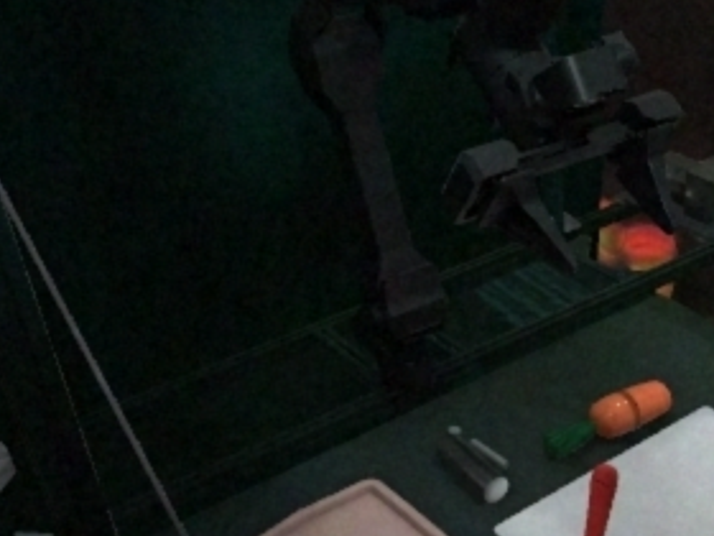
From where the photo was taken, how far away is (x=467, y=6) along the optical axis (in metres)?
0.802

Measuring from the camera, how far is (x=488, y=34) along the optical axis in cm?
76.4

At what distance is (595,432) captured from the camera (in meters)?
1.029

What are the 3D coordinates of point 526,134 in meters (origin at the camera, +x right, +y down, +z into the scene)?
(0.119, -0.095, 0.744)

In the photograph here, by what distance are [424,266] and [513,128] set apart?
332mm

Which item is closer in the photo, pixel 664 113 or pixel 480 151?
pixel 480 151

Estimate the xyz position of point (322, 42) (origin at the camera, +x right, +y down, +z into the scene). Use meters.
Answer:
(-0.030, -0.208, 1.013)

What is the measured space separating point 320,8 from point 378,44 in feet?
0.252

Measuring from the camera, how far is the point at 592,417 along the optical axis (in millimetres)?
1033

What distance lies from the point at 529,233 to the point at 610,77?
11.8 cm

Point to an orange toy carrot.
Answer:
(654, 402)

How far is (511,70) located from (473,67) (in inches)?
1.62

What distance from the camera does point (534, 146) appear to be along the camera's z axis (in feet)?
2.428

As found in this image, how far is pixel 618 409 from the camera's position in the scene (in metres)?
1.023

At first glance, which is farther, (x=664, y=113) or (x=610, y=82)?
(x=664, y=113)

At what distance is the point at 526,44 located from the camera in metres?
0.758

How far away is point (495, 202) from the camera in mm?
716
